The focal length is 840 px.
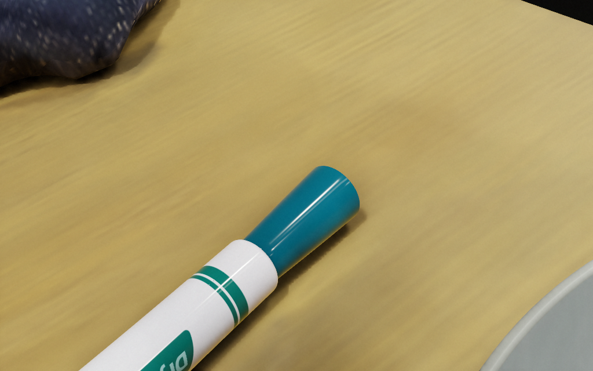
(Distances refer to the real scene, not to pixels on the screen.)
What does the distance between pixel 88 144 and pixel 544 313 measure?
0.199 m

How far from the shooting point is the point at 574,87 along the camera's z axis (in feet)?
0.939

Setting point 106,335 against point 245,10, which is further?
point 245,10

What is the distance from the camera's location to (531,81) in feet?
0.956

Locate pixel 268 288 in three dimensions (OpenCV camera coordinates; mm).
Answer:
(-7, 26, 214)

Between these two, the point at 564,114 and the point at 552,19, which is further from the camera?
the point at 552,19

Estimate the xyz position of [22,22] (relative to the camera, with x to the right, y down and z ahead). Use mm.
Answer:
(-97, -57, 297)

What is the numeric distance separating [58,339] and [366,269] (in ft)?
0.274

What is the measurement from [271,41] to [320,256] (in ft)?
0.407

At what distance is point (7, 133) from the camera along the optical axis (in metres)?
0.297

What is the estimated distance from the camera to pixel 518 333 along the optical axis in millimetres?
121

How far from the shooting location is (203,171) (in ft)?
0.884

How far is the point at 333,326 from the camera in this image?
0.214m

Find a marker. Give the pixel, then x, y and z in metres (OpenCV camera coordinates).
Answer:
(214,308), at (-0.020, 0.030, 0.201)

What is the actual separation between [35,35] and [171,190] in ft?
0.277

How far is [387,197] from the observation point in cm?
25.1

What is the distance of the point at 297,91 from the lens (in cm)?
30.0

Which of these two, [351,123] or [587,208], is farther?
[351,123]
